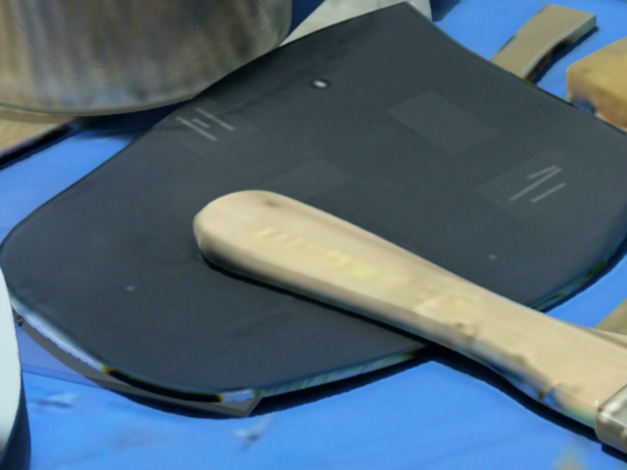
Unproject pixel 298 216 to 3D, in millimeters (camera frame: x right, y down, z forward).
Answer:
(-3, -4, 550)

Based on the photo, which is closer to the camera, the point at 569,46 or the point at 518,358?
the point at 518,358

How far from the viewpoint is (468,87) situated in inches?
23.51

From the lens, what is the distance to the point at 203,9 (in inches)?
23.62

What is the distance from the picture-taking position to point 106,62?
1.963ft

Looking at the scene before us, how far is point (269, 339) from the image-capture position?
0.524 metres

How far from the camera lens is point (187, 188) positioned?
1.889ft

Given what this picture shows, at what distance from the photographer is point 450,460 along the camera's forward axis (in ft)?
1.629

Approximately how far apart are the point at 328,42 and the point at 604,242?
9.6 cm

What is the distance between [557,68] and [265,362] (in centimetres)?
13.5

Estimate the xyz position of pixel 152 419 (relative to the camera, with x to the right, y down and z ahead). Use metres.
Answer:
(-0.029, 0.034, 0.512)

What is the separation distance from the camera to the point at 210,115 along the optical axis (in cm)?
59.9

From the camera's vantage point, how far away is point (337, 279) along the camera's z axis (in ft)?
1.741

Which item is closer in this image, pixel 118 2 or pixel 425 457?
pixel 425 457

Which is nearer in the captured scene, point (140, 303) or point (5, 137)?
point (140, 303)

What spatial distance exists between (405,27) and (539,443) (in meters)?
0.147

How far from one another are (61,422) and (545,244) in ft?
0.344
